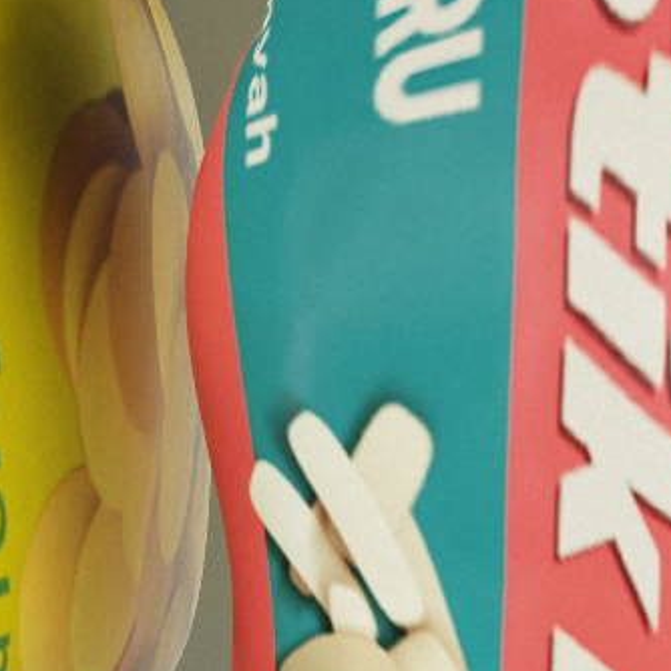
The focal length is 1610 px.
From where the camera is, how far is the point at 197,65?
248mm

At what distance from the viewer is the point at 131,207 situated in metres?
0.17

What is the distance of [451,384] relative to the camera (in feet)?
0.39

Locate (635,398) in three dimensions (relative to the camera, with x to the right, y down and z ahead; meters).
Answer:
(0.020, 0.004, 0.108)

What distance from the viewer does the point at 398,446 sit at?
122 millimetres

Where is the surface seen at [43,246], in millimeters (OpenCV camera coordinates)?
(-27, -8, 153)

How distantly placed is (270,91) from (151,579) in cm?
7.5

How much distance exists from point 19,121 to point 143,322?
2.6 centimetres

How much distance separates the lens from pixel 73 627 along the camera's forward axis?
0.16 meters

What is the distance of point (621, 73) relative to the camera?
104mm

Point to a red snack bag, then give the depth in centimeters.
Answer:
[595, 438], 11.1 centimeters

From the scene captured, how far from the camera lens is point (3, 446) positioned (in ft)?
0.49

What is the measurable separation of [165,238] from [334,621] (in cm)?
6.0

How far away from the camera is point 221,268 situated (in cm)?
12.7
